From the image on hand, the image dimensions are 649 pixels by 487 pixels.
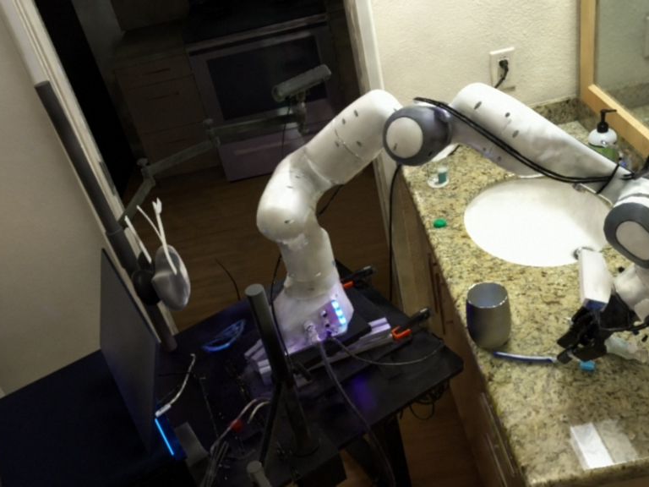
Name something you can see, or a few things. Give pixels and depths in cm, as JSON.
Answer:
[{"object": "silver metal cup", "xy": [482, 302], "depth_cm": 136.4}, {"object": "cabinet drawer", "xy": [493, 422], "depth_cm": 128.6}]

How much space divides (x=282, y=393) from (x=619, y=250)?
62.4 cm

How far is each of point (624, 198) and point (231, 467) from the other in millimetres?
898

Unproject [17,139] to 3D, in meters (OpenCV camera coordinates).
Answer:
(-0.872, -0.294, 1.935)

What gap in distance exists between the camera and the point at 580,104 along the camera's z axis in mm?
1980

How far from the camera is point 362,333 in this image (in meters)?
1.525

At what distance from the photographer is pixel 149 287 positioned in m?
1.565

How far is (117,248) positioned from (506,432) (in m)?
0.925

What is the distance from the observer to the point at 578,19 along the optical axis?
1.888 meters

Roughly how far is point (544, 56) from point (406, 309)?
98.4 centimetres

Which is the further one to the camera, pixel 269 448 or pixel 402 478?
pixel 402 478

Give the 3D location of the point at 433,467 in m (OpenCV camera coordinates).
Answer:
(0.342, 0.699, 2.119)

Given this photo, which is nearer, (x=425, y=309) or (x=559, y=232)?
(x=425, y=309)

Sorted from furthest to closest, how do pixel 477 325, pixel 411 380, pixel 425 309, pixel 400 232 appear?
pixel 400 232 → pixel 425 309 → pixel 411 380 → pixel 477 325

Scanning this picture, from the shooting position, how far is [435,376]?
1461 millimetres

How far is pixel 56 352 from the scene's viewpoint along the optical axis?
2.365 metres

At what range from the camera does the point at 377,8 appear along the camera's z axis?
182.9cm

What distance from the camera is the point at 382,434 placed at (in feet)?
6.055
